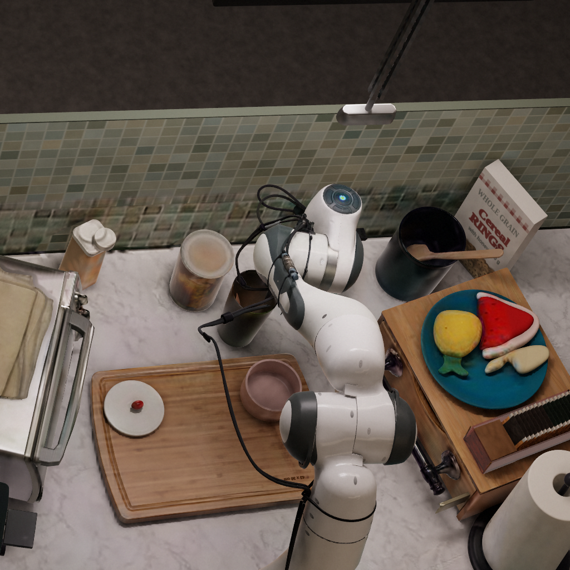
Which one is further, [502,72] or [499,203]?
[502,72]

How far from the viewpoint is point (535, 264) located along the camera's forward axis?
4535 mm

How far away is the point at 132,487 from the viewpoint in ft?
13.287

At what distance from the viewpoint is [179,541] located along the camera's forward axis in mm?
4045

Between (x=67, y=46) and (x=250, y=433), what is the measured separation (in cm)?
171.2

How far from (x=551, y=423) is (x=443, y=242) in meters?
0.481

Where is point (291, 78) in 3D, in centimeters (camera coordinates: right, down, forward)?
(1.6, -52.6, 568.1)

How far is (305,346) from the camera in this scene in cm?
430.7

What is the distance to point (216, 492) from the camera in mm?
4087

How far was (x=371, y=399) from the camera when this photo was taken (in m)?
3.517

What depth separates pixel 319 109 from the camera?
4.014 metres

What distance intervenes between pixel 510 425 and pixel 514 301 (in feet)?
0.981

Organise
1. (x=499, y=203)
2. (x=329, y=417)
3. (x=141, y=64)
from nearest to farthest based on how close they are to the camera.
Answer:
(x=329, y=417), (x=499, y=203), (x=141, y=64)

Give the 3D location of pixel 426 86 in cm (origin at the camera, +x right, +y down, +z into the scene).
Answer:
(36.6, -51.6, 577.8)

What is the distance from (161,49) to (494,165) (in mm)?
1568

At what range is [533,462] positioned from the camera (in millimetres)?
3964

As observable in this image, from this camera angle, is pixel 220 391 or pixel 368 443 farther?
pixel 220 391
